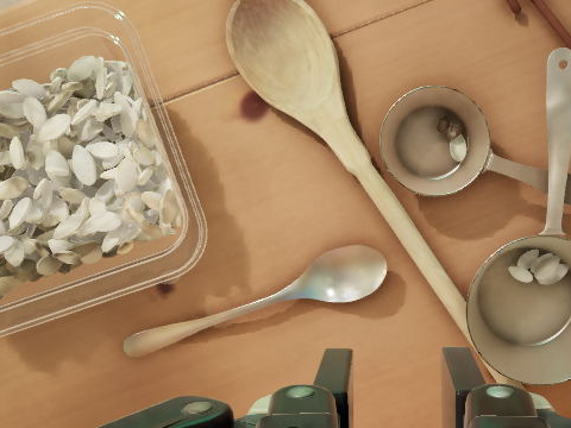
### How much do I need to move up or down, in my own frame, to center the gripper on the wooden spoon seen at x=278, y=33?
Up: 12.5 cm

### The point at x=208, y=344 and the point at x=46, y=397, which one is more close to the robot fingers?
The point at x=208, y=344

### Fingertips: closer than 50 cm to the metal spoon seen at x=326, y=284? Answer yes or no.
Yes

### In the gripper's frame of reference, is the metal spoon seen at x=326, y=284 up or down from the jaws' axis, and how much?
Down: 2.3 cm

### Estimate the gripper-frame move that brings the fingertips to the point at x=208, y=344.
Left: 10.8 cm, down: 6.0 cm, forward: 26.1 cm

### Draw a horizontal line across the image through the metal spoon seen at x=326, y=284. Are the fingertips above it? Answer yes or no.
No

